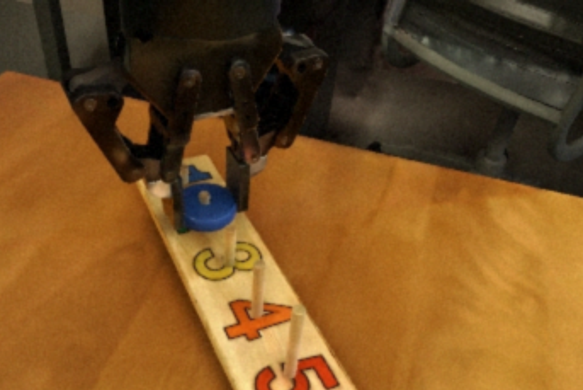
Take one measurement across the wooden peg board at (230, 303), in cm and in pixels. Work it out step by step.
Actual span ≈ 5.6 cm
Endpoints: (200, 319), (285, 277)
Span in pixels = √((285 − 200)² + (319 − 277)²) = 95 px
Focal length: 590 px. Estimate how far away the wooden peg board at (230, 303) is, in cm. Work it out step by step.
Depth = focal length × actual span ÷ span in pixels = 590 × 5.6 ÷ 95 = 34.8 cm
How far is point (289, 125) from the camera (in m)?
0.33
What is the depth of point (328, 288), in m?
0.36
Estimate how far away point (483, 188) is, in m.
0.44
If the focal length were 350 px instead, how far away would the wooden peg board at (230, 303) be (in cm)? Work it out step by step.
Depth = focal length × actual span ÷ span in pixels = 350 × 5.6 ÷ 95 = 20.6 cm
